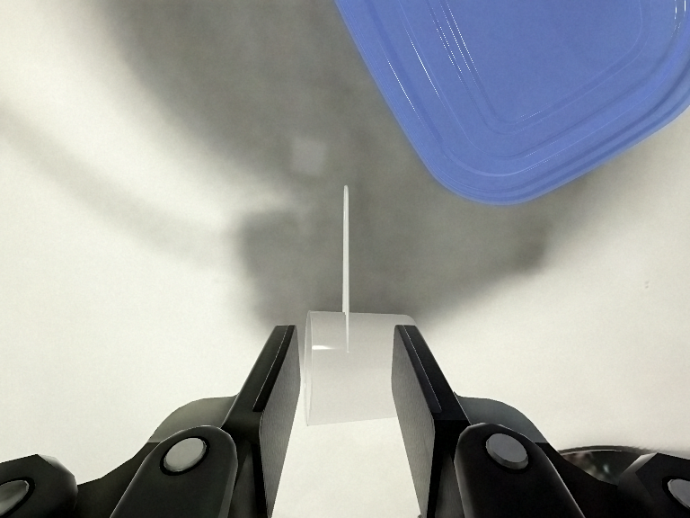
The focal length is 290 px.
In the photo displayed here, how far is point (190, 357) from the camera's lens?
6.26 inches

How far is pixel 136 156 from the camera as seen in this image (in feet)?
0.396

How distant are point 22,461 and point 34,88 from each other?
144mm

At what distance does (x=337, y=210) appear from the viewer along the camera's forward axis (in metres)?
0.129

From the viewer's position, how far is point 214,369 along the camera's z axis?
16.2 centimetres

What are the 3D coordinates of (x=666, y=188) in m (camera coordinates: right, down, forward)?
(0.141, -0.031, 0.125)

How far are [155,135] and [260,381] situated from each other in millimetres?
115

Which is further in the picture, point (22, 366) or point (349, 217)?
point (22, 366)

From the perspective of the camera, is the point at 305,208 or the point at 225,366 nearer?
the point at 305,208

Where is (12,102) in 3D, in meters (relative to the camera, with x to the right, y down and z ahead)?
(-0.132, -0.062, 0.113)

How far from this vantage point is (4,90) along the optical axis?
0.112 metres

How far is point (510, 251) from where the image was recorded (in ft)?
0.446

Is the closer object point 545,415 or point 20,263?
point 20,263

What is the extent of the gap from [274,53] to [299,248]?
7.8cm

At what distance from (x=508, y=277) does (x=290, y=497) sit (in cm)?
21.1

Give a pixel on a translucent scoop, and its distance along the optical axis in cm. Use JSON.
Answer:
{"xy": [351, 385], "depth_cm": 10.8}

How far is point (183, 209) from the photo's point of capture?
12.9 cm

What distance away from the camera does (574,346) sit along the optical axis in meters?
0.156
